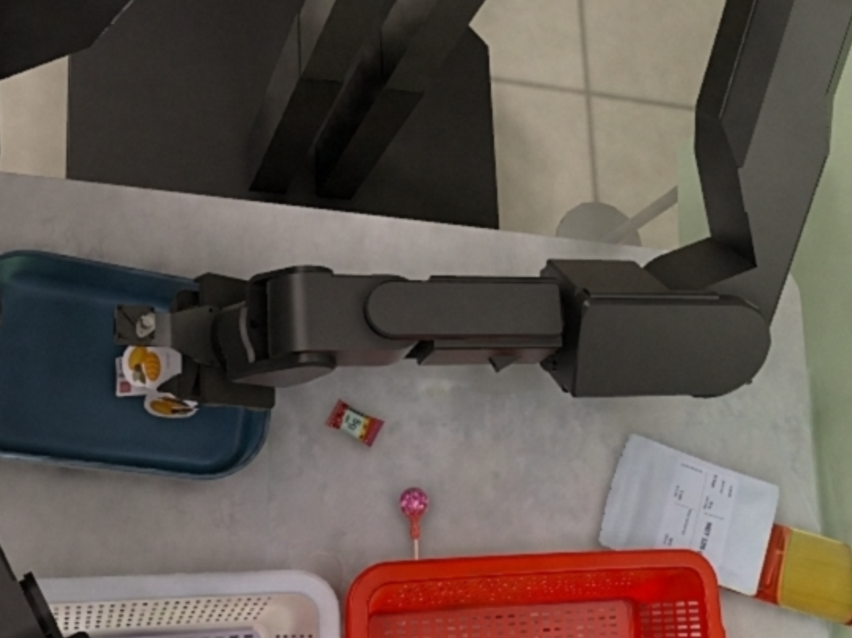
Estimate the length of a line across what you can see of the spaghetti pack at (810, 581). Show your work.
Actual size ≈ 8.5 cm
Edges: (802, 612), (824, 536)
Size in the image = sqrt((824 - 802)^2 + (612 - 536)^2) = 79 px
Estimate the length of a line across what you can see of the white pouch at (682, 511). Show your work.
Actual size ≈ 18.0 cm
Edges: (611, 487), (767, 541)
Size in the image = sqrt((767 - 611)^2 + (541 - 487)^2) = 165 px
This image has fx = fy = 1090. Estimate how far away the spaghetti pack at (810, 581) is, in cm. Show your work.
Depth = focal length * actual size / size in the image = 1090 * 8.5 / 79 = 117.3 cm
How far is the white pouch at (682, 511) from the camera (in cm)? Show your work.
Depth = focal length * actual size / size in the image = 1090 * 18.0 / 165 = 118.9 cm
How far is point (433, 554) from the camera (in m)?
1.015
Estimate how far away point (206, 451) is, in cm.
94.5
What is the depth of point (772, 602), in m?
1.143
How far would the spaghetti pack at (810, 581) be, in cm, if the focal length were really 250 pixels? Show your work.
Depth = focal length * actual size / size in the image = 250 * 8.5 / 79 = 26.9 cm
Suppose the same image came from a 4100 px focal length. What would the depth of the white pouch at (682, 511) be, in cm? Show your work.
Depth = focal length * actual size / size in the image = 4100 * 18.0 / 165 = 447.3 cm
